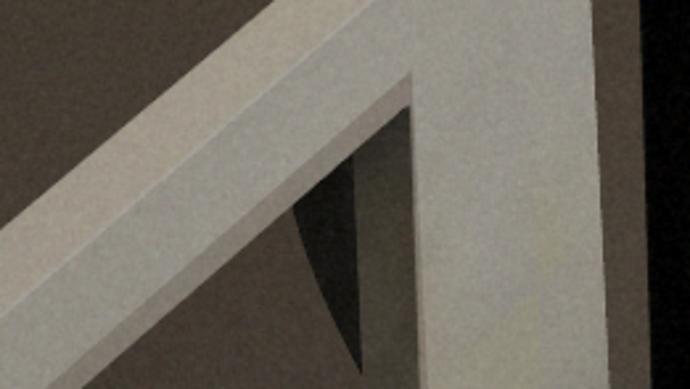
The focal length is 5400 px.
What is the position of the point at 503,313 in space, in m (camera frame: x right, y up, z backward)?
(0.024, -0.018, -0.815)

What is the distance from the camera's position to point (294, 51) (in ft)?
2.425

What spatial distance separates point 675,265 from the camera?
112.7 cm

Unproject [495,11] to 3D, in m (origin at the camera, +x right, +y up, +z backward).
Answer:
(0.022, 0.026, -0.776)

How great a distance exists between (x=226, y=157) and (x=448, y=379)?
0.089 meters

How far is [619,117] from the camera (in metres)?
1.486

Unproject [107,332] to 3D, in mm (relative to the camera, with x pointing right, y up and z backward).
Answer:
(-32, -18, -725)

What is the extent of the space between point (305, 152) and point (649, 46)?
1.145 ft

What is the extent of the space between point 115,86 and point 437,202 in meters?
0.728

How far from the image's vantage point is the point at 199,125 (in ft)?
2.391

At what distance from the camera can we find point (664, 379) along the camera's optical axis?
115.1 centimetres

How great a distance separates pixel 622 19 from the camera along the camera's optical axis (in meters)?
1.516

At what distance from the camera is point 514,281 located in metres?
0.814

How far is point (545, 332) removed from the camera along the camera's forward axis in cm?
82.8

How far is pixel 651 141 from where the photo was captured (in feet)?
3.634

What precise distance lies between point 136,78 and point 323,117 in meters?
0.764
